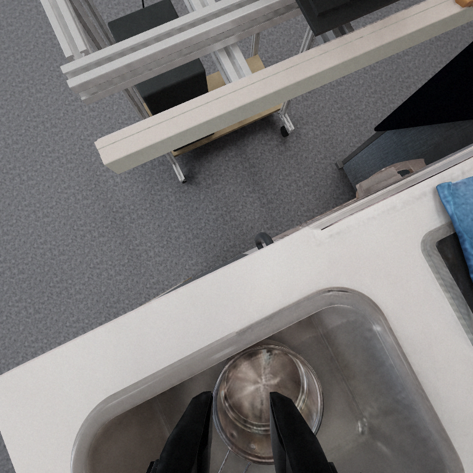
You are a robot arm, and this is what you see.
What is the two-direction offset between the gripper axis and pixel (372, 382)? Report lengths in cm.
11.3 cm to the right, 1.8 cm down
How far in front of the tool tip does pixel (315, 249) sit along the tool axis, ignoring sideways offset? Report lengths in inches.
1.2 in
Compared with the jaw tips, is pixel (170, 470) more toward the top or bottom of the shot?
bottom
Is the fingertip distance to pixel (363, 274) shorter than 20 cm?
yes
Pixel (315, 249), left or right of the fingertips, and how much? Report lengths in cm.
5.7 cm to the right
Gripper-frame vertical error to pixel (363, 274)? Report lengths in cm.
7.6 cm up
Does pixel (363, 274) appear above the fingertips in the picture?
yes
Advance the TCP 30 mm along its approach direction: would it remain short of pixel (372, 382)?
yes
